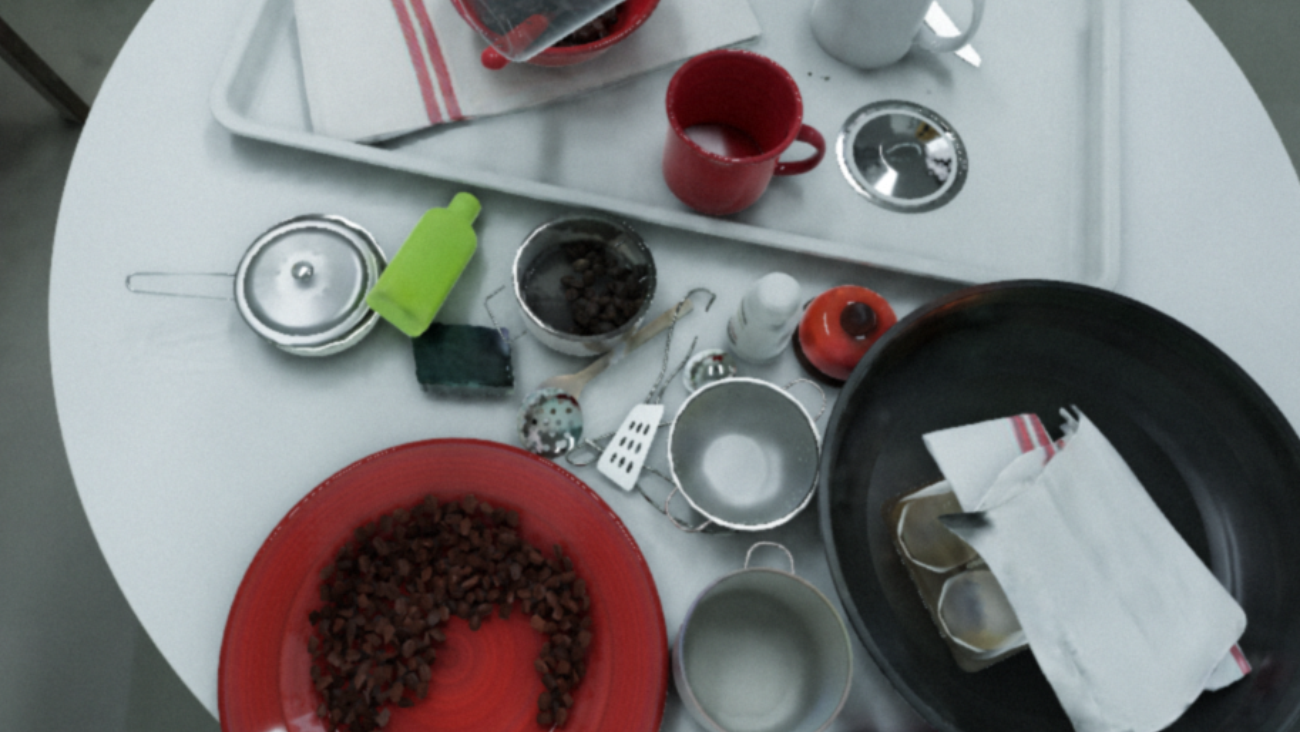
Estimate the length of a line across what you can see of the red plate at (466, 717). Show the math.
True size ≈ 25.5 cm
Opposite edges: (229, 610), (663, 610)
Size in pixels = 663 − 229 = 434 px
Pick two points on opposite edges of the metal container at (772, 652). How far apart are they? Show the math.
True size ≈ 9.9 cm
Opposite edges: (697, 720), (829, 602)
Size in pixels = √((829 − 697)² + (720 − 602)²) = 177 px
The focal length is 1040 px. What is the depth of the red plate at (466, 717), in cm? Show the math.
Distance = focal length × true size ÷ size in pixels = 1040 × 25.5 ÷ 434 = 61.1 cm
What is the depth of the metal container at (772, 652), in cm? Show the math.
Distance = focal length × true size ÷ size in pixels = 1040 × 9.9 ÷ 177 = 58.2 cm
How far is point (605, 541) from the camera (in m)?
0.637
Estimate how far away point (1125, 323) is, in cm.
68.6
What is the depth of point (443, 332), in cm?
69.0
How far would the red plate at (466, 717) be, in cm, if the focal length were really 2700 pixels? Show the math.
Distance = focal length × true size ÷ size in pixels = 2700 × 25.5 ÷ 434 = 158.6 cm
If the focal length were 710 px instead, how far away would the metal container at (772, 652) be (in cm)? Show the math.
Distance = focal length × true size ÷ size in pixels = 710 × 9.9 ÷ 177 = 39.7 cm
